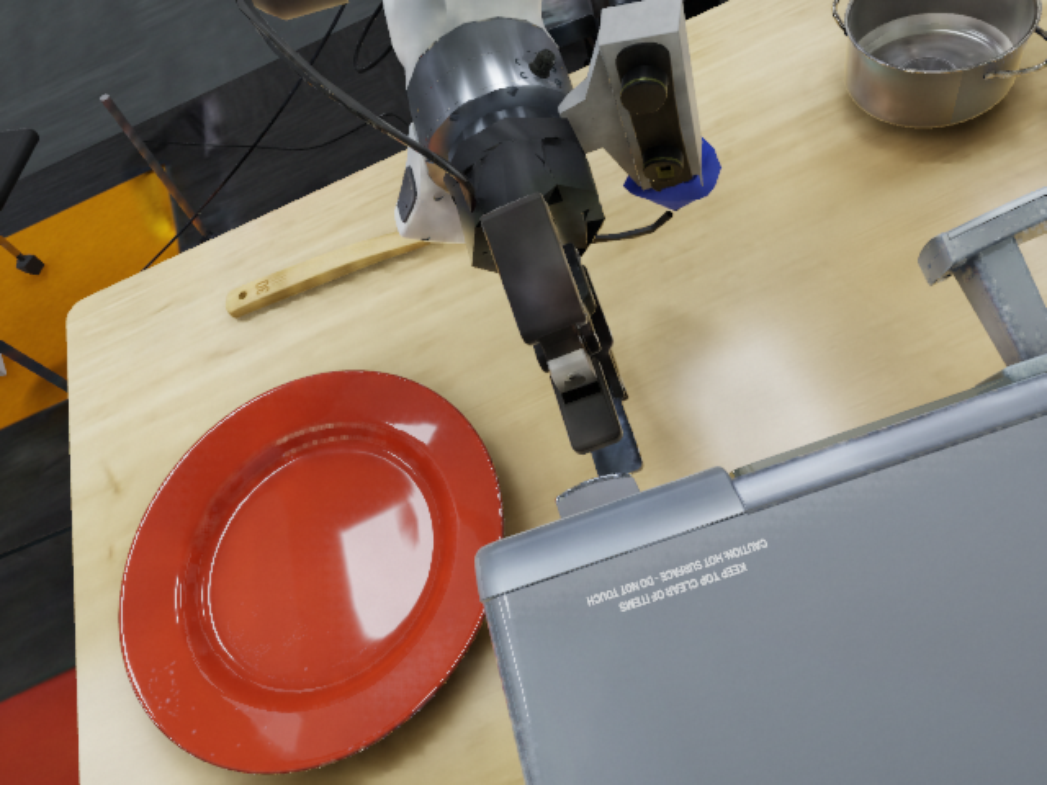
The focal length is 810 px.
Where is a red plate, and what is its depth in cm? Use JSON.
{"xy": [300, 493], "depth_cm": 55.5}
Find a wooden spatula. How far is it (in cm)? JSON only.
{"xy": [380, 247], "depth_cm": 63.9}
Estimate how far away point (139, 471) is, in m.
0.601
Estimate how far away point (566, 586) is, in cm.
22.1
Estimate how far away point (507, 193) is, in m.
0.380
